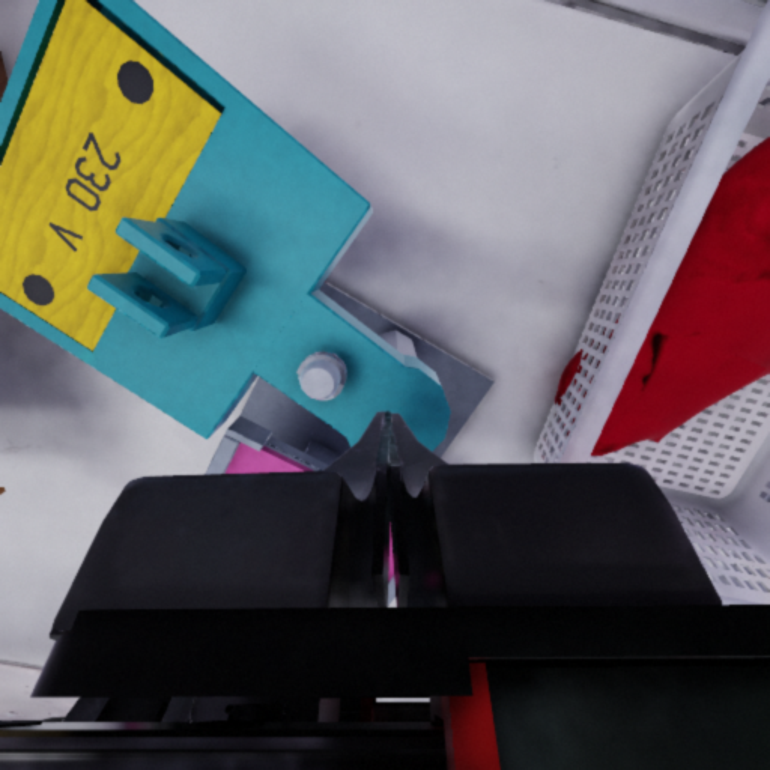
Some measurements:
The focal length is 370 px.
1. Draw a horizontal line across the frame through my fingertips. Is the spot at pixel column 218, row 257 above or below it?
Above
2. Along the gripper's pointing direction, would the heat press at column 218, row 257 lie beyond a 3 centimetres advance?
Yes
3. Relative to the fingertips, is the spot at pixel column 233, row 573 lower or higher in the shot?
Lower
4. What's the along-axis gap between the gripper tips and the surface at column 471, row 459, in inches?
3.1 inches
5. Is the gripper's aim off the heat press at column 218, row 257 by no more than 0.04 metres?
No
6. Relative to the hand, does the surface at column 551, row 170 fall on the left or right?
Right
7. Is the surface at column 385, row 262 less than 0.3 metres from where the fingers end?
Yes
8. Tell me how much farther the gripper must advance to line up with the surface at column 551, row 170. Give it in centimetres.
20.3 centimetres
